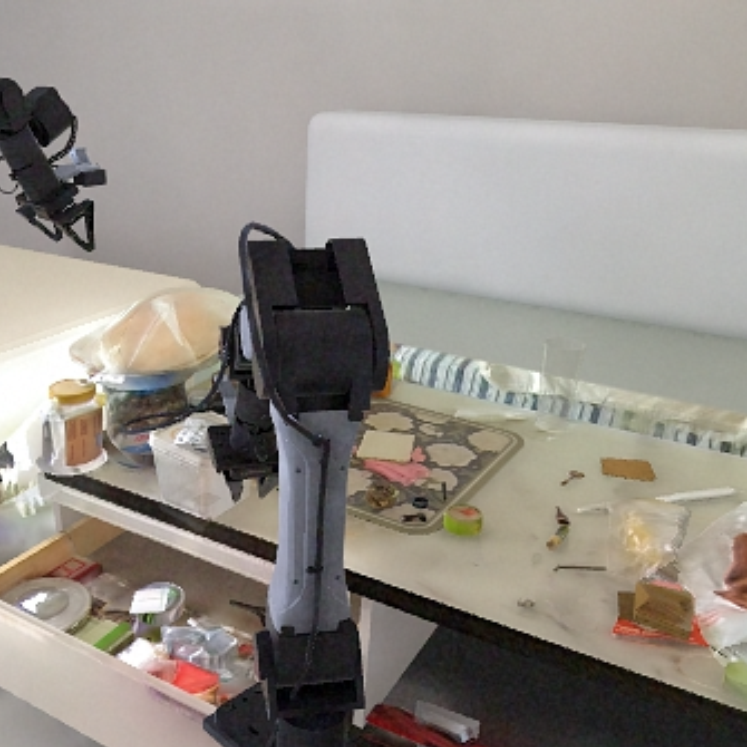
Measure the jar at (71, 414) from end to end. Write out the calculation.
Actual size ≈ 14.3 cm
Edges: (71, 379), (71, 474)
Size in the image = 474 − 379 = 95 px
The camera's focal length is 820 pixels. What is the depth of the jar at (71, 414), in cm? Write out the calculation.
Depth = focal length × actual size / size in the image = 820 × 14.3 / 95 = 123.4 cm
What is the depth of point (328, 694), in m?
0.694
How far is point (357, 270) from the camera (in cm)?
60.3
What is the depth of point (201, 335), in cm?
122.3
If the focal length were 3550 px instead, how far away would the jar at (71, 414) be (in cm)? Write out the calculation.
Depth = focal length × actual size / size in the image = 3550 × 14.3 / 95 = 534.4 cm
